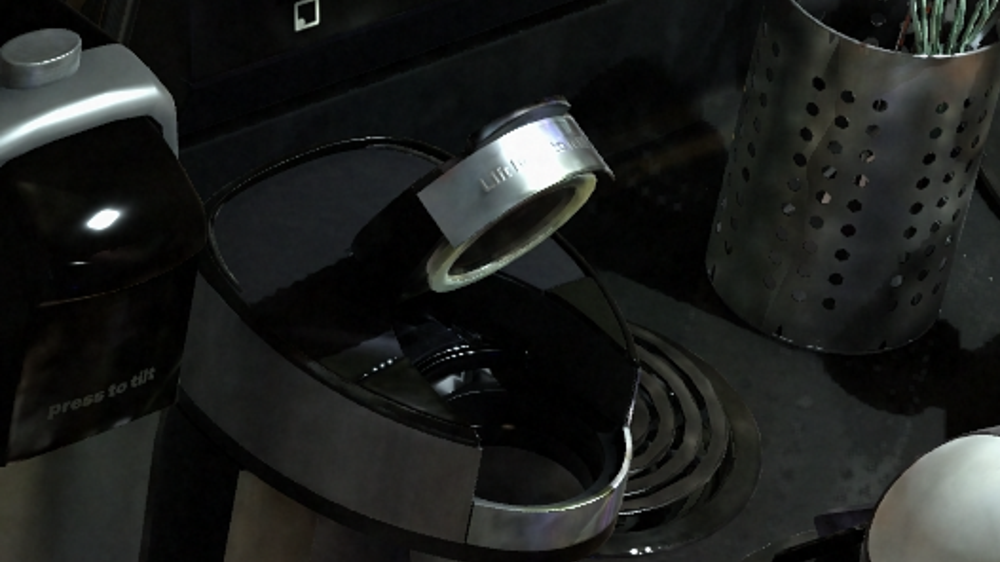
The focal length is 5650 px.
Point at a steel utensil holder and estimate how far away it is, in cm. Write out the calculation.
Pixel: (780, 149)
Endpoints: (732, 141), (969, 200)
Size in pixels = √((969 - 732)² + (200 - 141)²) = 244 px
Real size ≈ 11.8 cm
Distance = focal length × real size / size in pixels = 5650 × 11.8 / 244 = 273.2 cm
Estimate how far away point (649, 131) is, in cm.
286.2
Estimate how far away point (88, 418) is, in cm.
222.0
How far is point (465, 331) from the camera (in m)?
2.314
